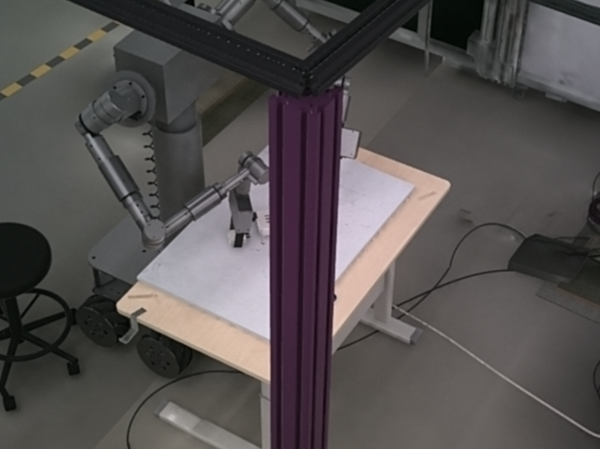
What is the depth value of the spot at (227,278)?
Approximately 3.69 metres.
The stool located at (6,265) — depth?
About 3.94 metres.
Which lies at a shorter distance from the camera: the spot at (331,423) or the spot at (392,74)?
Should be the spot at (331,423).
The spot at (470,101) or the spot at (521,294), which one's closer?
The spot at (521,294), by the look of it.
Distance from camera to the spot at (151,252): does it exceed 10 metres? Write 1 for yes and 0 for no.
0
For this image, determine the depth of the spot at (576,332).
Approximately 4.41 metres.
